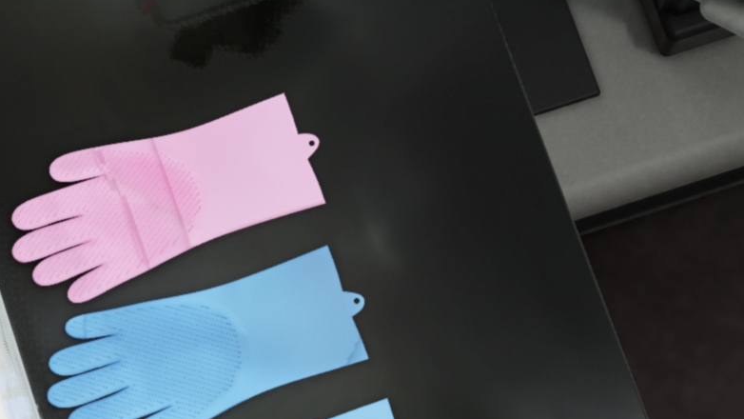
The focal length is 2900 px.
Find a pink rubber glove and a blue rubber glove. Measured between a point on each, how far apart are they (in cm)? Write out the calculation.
Pink rubber glove: pixel (147, 227), depth ≈ 304.3 cm
Blue rubber glove: pixel (196, 362), depth ≈ 300.8 cm
Gap in the image plane ≈ 14.9 cm
Depth gap = 304.3 - 300.8 = 3.5 cm
Straight-line distance = sqrt(gap in the image plane^2 + depth gap^2) = sqrt(14.9^2 + 3.5^2) = 15.3 cm
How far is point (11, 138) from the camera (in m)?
3.075
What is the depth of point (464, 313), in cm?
303.1
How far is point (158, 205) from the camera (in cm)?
305.0
